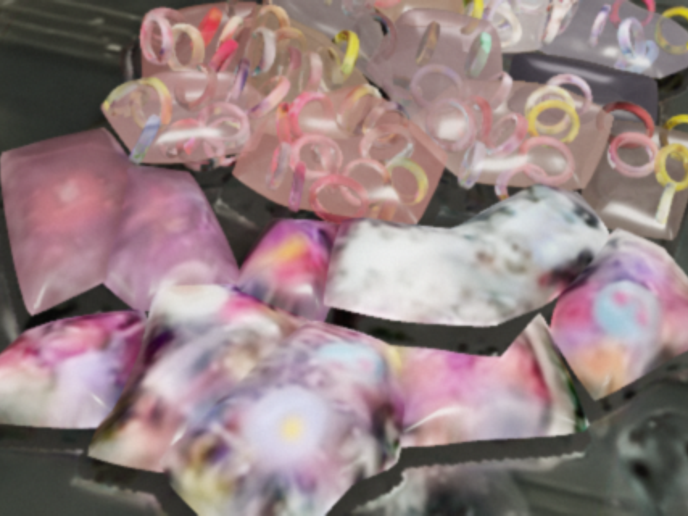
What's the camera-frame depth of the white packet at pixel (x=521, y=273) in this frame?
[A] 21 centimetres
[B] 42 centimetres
[B]
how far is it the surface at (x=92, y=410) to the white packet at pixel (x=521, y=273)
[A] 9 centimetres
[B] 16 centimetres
[B]
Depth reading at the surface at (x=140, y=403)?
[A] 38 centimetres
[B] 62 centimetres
[A]
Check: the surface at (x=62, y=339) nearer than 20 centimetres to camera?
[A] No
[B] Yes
[A]
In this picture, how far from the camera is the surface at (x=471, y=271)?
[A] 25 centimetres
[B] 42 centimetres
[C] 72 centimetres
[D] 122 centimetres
[B]
